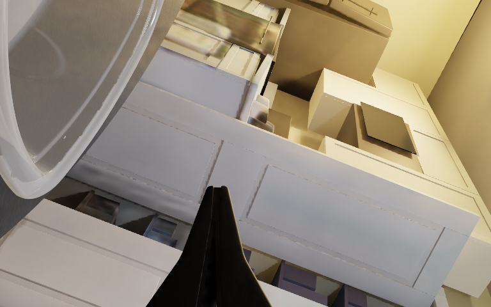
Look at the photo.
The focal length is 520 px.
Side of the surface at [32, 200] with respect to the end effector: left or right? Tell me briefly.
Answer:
The surface at [32, 200] is positioned to the gripper's left.
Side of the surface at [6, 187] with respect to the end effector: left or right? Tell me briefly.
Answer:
The surface at [6, 187] is positioned to the gripper's left.
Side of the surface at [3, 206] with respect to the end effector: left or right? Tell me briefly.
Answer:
The surface at [3, 206] is positioned to the gripper's left.
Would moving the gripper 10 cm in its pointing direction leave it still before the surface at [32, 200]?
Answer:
yes
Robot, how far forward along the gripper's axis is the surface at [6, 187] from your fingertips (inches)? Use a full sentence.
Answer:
Counting only the direction the gripper points, the surface at [6, 187] is ahead of the jaw tips by 5.7 in.
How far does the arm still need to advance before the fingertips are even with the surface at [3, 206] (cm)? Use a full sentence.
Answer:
The approach depth from the fingertips to the surface at [3, 206] is about 14.3 cm.
